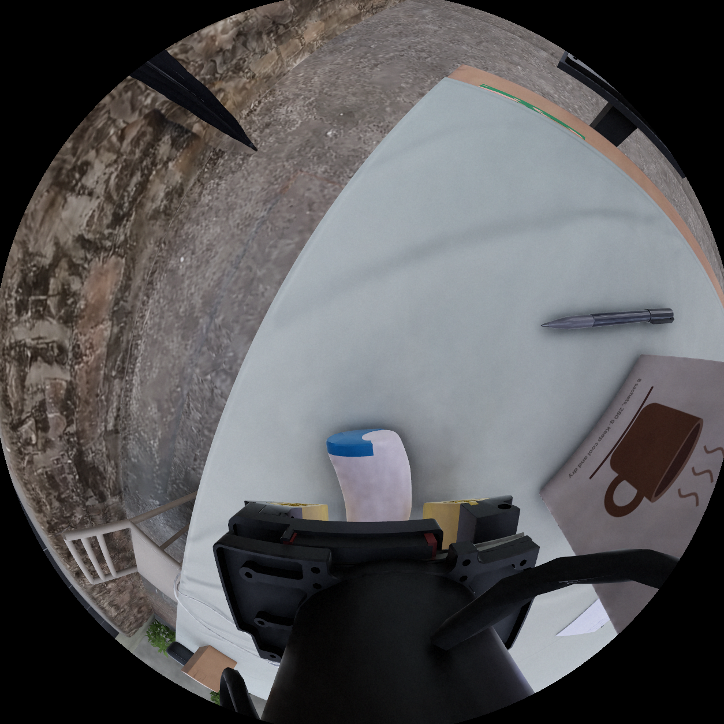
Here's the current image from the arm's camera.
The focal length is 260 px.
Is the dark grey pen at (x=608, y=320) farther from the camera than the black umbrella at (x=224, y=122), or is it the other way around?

the black umbrella

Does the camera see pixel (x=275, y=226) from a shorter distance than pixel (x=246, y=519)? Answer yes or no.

no

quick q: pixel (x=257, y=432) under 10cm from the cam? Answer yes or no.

no

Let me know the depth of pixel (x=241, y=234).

61.9cm

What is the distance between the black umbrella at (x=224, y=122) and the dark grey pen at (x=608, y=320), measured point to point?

88.8cm

